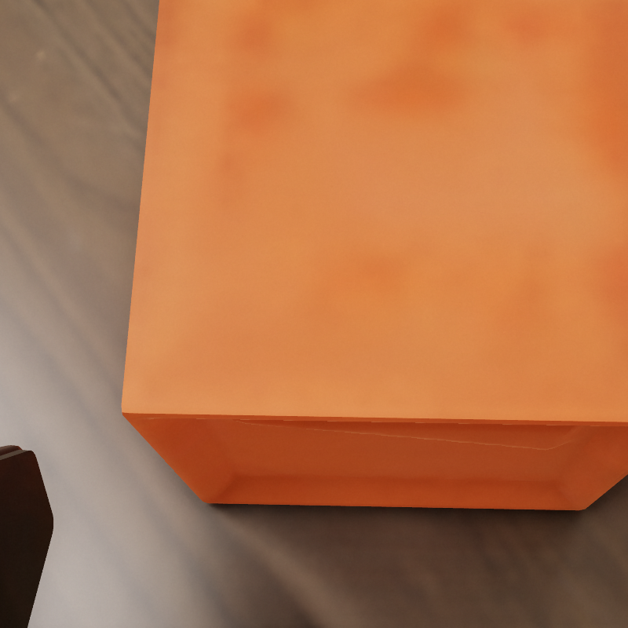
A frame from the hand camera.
### How deep is the spot at pixel 261,141 relative to the fingertips, in the gripper's pointing direction? Answer in a sentence.
It's 25mm.

### Quick one: lateral offset from the jaws to the spot at pixel 261,141? Tell me briefly.
Something like 16mm to the left.

### With a tolerance of 10mm, is the gripper pointed at the spot at pixel 414,212? (Y/N)
N

### How far is the spot at pixel 414,212 from me, looking through this camera? Tell me briefly.
Roughly 108mm.

